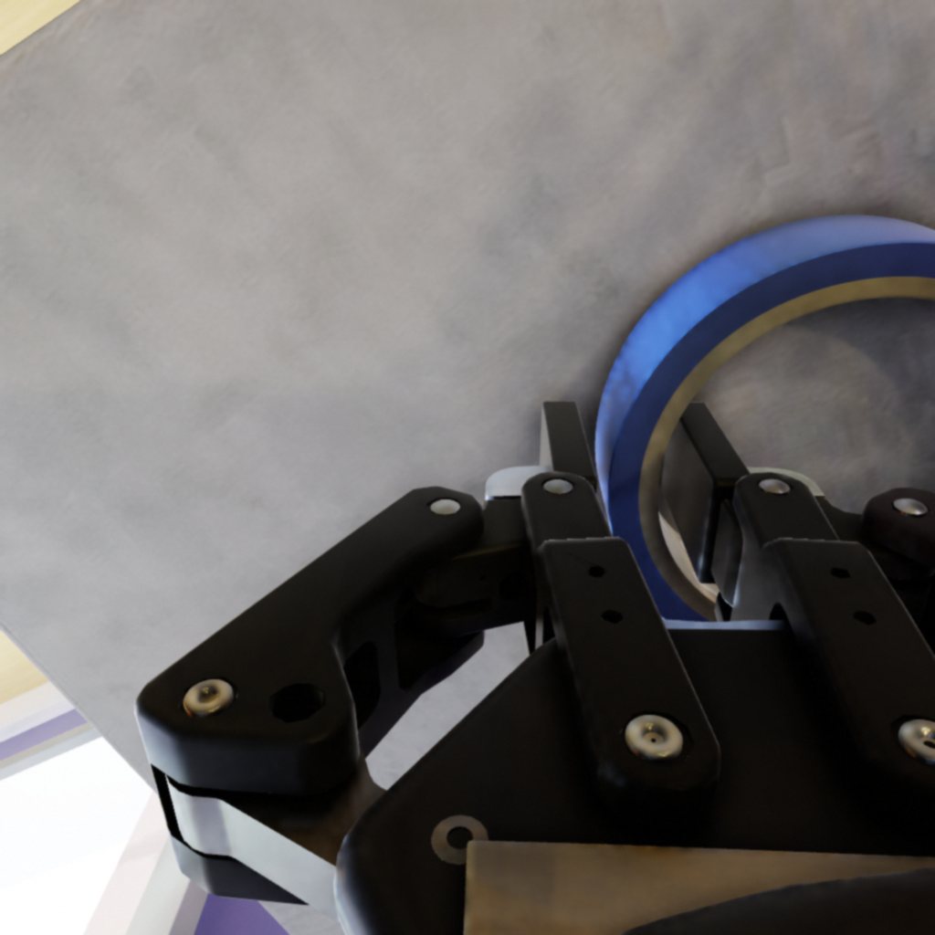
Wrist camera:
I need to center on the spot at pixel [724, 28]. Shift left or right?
right

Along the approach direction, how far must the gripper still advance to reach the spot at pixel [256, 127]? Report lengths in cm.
0.9

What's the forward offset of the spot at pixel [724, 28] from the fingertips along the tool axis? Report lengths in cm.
0.8

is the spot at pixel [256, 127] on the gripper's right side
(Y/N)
N

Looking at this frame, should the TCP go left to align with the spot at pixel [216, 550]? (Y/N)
Y

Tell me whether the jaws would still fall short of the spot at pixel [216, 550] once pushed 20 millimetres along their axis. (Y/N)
N

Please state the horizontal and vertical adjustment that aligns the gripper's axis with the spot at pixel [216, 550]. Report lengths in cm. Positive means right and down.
[-9.6, 3.5]

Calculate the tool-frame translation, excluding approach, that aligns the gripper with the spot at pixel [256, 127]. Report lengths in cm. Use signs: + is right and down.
[-7.4, -6.3]

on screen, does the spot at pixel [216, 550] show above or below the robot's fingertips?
below

